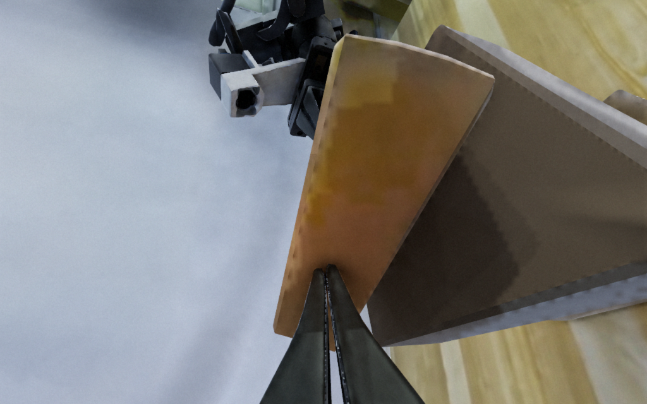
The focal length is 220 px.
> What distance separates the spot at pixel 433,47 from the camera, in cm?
Close to 13.4 centimetres.
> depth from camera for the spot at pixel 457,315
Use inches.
3.9 inches from the camera.
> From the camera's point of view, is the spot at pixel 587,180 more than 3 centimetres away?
yes
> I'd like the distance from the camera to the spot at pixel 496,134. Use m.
0.090 metres or so.
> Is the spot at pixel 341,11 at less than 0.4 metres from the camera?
no
